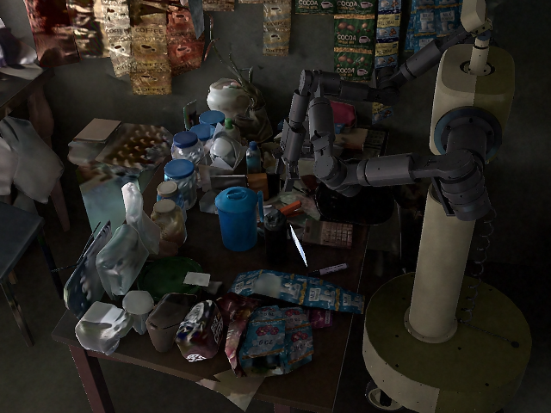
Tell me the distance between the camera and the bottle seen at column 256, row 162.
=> Looks like 2.30 m.
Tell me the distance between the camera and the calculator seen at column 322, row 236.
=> Looks like 2.16 m.
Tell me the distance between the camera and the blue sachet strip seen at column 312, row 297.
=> Looks like 1.89 m.
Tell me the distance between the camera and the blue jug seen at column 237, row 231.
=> Looks like 2.06 m.
